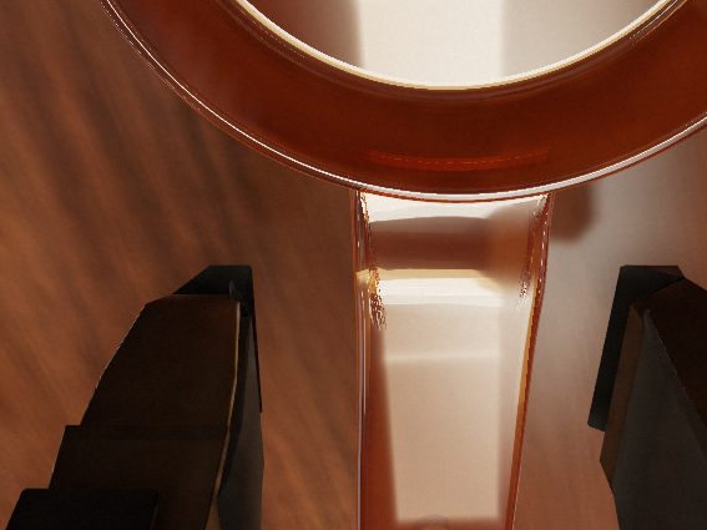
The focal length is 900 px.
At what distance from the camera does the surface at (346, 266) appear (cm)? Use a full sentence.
Along the camera's viewing axis, the surface at (346, 266) is 13.5 centimetres out.

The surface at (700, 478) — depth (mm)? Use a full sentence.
The surface at (700, 478) lies at roughly 80 millimetres from the camera.

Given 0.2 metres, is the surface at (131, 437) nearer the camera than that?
Yep.

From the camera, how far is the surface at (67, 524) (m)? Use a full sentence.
The camera sees the surface at (67, 524) at a depth of 0.073 metres.

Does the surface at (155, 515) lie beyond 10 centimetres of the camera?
Nope.

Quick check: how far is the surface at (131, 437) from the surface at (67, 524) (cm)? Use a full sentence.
From the surface at (131, 437) to the surface at (67, 524) it is 1.1 centimetres.

